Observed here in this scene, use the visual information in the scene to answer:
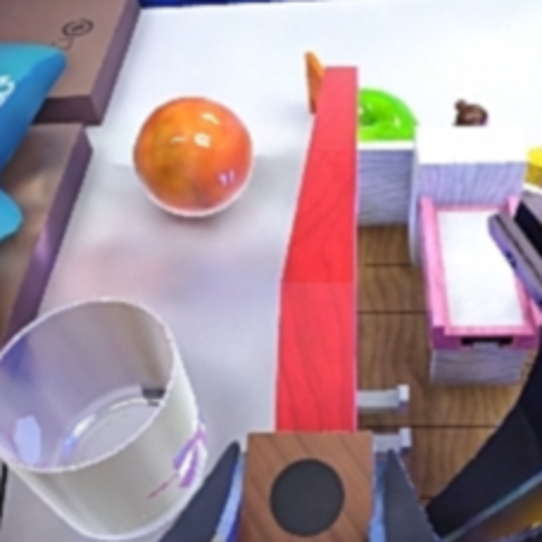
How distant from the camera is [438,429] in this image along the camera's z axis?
11.56 inches

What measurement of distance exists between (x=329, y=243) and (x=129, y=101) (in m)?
0.443

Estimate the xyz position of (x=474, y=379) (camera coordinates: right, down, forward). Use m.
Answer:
(0.094, 0.048, 0.299)

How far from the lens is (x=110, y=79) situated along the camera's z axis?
0.557 m

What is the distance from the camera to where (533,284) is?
0.194 metres

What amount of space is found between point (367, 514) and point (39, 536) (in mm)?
298

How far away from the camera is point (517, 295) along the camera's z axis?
273 mm

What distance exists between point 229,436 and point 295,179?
7.59 inches

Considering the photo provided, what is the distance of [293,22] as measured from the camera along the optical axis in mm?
609

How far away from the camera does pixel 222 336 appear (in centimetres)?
40.3

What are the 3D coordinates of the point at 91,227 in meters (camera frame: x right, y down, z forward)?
(-0.120, -0.033, 0.470)

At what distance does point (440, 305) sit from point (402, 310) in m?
0.065

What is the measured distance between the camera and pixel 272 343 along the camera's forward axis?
1.297 feet

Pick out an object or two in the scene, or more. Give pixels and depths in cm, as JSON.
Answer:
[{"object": "white toy furniture", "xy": [445, 172], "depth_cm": 29.2}, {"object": "fruit", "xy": [200, 172], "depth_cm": 40.9}, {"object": "cup", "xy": [93, 386], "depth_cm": 36.4}]

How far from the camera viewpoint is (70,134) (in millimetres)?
487
